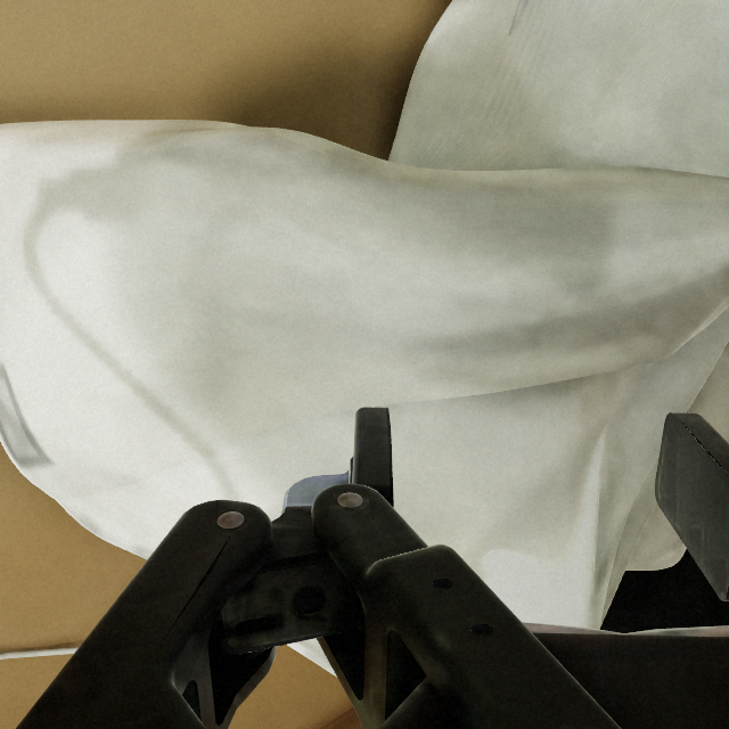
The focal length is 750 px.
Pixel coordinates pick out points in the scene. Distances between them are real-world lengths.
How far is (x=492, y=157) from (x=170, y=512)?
0.165m

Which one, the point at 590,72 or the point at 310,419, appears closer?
the point at 590,72

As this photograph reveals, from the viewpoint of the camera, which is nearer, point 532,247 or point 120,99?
point 532,247

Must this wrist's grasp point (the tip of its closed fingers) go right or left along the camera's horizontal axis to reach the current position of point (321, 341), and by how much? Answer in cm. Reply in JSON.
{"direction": "left", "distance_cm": 4.5}

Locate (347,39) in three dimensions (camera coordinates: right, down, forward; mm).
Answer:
(-5, -89, 205)

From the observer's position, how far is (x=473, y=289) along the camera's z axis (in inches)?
5.11

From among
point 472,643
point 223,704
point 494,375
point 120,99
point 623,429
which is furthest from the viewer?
point 120,99

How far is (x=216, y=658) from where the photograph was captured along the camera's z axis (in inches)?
4.67

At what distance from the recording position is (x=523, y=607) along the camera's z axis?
23.4cm

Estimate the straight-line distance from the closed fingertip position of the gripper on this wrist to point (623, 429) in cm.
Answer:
3.9

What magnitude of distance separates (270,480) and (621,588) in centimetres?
16.0

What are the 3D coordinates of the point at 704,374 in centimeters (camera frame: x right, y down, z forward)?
(8.3, 0.2, 18.3)

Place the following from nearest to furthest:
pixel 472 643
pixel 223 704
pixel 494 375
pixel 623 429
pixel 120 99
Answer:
1. pixel 472 643
2. pixel 223 704
3. pixel 494 375
4. pixel 623 429
5. pixel 120 99

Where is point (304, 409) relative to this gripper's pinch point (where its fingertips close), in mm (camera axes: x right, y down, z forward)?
(-52, -4, 41)

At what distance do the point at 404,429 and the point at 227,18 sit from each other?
0.120 m

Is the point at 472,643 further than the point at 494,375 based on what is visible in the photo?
No

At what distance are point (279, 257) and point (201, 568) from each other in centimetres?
7.2

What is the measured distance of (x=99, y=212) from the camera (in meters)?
0.172

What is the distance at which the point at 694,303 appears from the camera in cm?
12.6

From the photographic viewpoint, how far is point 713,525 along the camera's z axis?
138 mm

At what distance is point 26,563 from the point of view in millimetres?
356

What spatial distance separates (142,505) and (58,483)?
0.039 meters

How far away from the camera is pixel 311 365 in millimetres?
187

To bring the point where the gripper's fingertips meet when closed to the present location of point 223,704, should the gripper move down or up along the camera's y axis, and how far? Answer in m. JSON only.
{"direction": "down", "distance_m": 0.033}

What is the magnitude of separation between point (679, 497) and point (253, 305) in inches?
3.94

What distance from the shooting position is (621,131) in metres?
0.123

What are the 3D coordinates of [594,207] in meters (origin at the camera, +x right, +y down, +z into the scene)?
(0.036, -0.025, 0.118)
